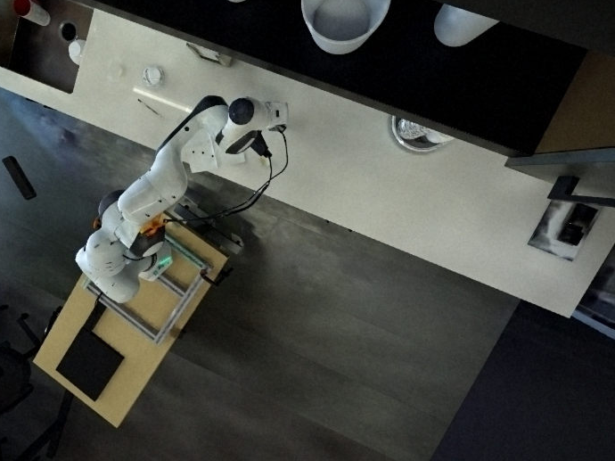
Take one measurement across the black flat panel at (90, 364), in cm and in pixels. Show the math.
Actual size: about 28.4 cm
Opposite edges: (67, 349), (111, 378)
Size in pixels = sqrt((111 - 67)^2 + (378 - 349)^2) = 53 px
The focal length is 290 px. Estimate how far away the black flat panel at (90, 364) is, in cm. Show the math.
Distance = focal length * actual size / size in pixels = 290 * 28.4 / 53 = 155.4 cm
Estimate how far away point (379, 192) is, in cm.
112.1
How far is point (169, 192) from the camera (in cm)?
75.5
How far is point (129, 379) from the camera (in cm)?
150.6
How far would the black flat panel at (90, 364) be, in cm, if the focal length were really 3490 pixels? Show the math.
Distance = focal length * actual size / size in pixels = 3490 * 28.4 / 53 = 1870.1 cm
